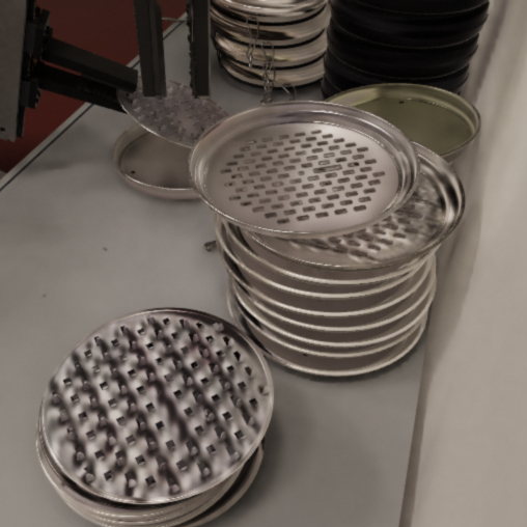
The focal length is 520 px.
gripper aperture needed for the toothed disc at column 175, row 420?
A: 4.7in
B: 3.0in
C: 7.3in
-> A
What's the depth to the round slotted metal plate at column 284, row 120?
A: 64.1in
B: 7.5in
C: 15.3in
D: 31.3in
-> C
How far away from the viewer does the toothed disc at column 175, row 420 sit?
A: 5.8in
B: 3.3in
C: 10.2in
D: 1.9in
-> C
